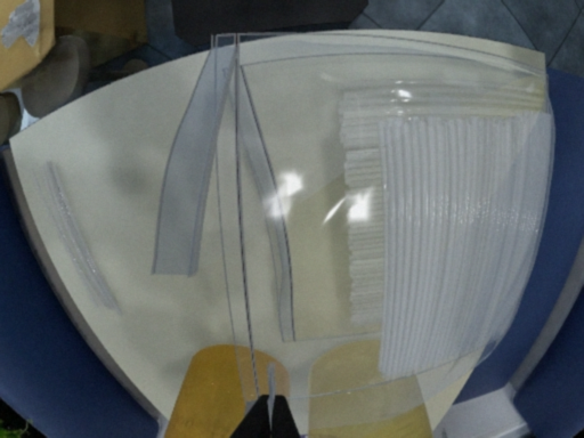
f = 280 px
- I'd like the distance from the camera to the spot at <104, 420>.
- 70.9 cm.
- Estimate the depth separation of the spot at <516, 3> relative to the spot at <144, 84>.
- 50.2 cm.
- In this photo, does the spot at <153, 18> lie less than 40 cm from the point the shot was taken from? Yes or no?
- No.
